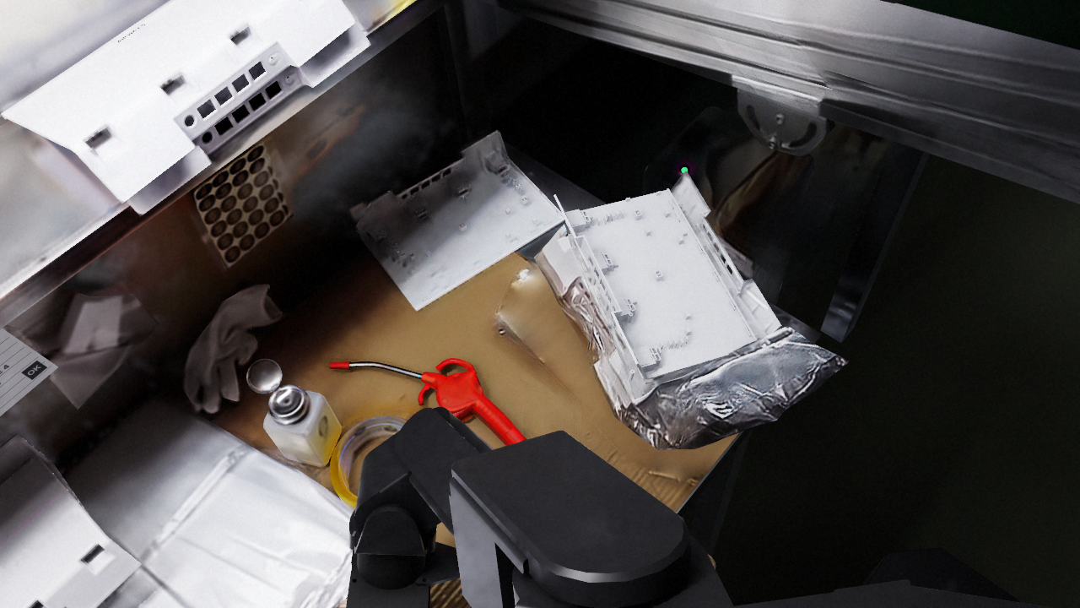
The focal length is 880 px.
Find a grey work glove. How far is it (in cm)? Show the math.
Position in the image: (207, 355)
Edge pixels: (195, 411), (260, 284)
Size in the image = sqrt((260 - 195)^2 + (411 - 284)^2) = 143 px
Real size: about 15.6 cm
Distance = focal length * real size / size in the image = 880 * 15.6 / 143 = 96.0 cm
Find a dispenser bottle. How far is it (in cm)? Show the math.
Position in the image: (305, 441)
Edge pixels: (278, 448), (335, 415)
Size in the image = sqrt((335 - 278)^2 + (448 - 415)^2) = 66 px
Real size: about 6.7 cm
Distance = focal length * real size / size in the image = 880 * 6.7 / 66 = 89.3 cm
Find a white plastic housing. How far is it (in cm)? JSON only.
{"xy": [664, 289], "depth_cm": 95.4}
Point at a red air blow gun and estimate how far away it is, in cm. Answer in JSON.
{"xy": [454, 397], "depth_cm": 96.4}
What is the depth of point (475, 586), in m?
0.524
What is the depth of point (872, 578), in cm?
143.4
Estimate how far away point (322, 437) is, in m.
0.919
